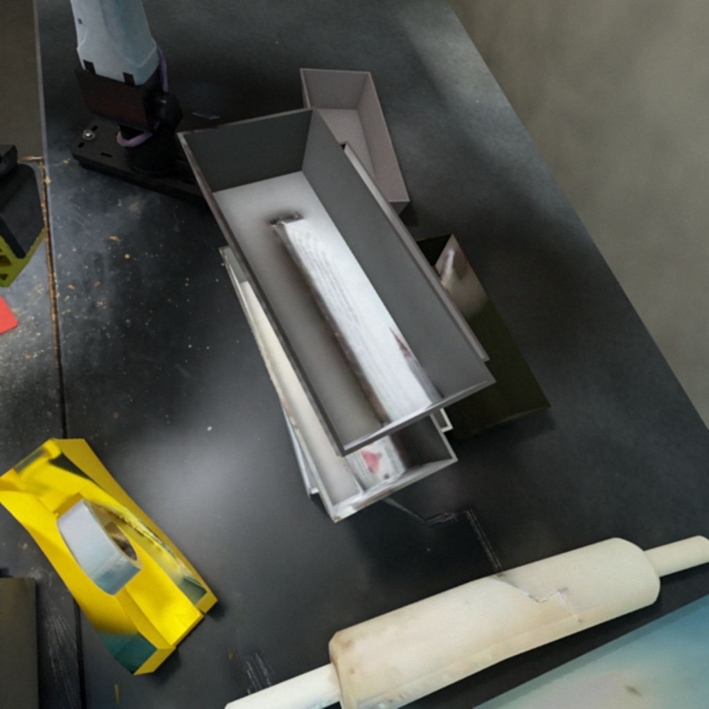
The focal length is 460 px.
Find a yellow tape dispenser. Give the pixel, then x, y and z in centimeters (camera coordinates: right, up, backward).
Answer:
[113,536], at (-21.1, -15.9, -39.8)

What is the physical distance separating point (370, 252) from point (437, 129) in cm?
53.7

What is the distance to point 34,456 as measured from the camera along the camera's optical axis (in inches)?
14.82

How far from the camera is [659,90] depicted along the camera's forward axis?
141.5 centimetres

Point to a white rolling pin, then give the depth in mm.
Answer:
[571, 604], 426 mm

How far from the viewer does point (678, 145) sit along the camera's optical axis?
139.3 cm

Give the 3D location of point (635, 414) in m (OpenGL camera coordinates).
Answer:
(0.373, -0.079, -0.604)

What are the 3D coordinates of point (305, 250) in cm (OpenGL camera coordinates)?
(-3.9, 8.3, -36.7)

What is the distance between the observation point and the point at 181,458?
1.562 feet

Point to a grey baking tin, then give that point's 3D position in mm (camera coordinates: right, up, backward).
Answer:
[353, 379], at (-1, -18, -326)

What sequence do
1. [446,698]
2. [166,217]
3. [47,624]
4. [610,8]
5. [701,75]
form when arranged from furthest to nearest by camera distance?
[610,8] → [701,75] → [166,217] → [446,698] → [47,624]

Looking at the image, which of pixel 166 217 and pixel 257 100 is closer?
pixel 166 217

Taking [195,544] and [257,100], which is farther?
[257,100]

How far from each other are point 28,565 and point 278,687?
25.1 cm

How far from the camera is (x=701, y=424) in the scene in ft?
2.022

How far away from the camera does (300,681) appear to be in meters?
0.377

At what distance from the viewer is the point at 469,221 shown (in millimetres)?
698

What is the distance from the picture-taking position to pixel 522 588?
0.430 m

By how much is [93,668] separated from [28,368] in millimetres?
299

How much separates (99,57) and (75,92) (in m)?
0.286
